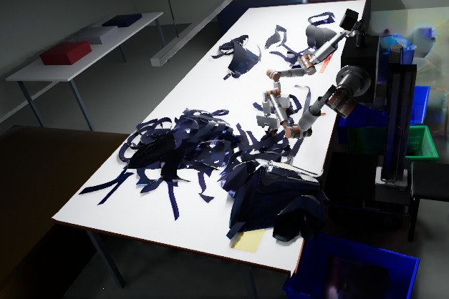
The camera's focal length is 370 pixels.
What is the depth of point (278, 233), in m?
1.782
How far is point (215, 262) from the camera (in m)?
2.673
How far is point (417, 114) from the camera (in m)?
3.624
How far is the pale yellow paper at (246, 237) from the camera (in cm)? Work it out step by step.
Real size ≈ 11.1 cm
Edges: (239, 234), (259, 243)
Size in pixels = √((259 - 239)² + (243 - 234)²) = 22 px
Distance from the camera = focal length × real size / size in pixels = 370 × 11.1 / 22 = 186.7 cm
